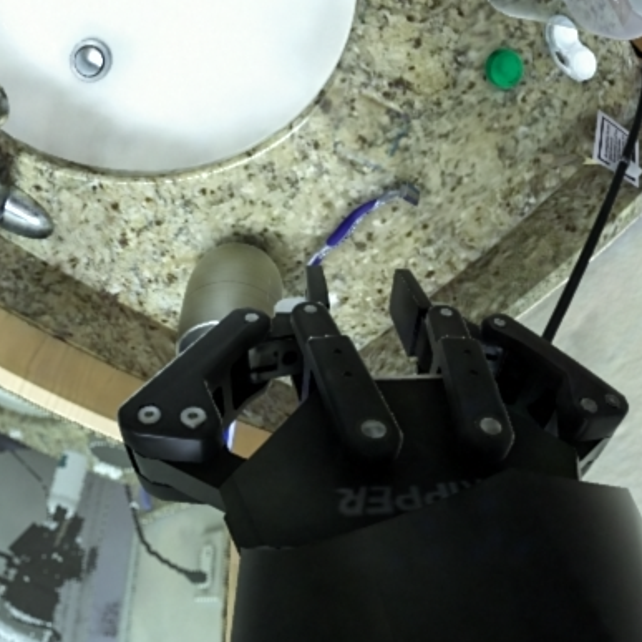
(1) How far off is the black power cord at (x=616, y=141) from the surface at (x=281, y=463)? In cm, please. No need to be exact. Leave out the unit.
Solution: 36
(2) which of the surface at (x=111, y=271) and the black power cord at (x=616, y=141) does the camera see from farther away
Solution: surface at (x=111, y=271)
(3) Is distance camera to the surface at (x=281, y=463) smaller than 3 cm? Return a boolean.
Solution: False
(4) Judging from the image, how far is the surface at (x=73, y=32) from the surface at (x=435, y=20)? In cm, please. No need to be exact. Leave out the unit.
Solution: 38
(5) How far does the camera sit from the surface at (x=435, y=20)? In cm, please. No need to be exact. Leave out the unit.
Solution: 22
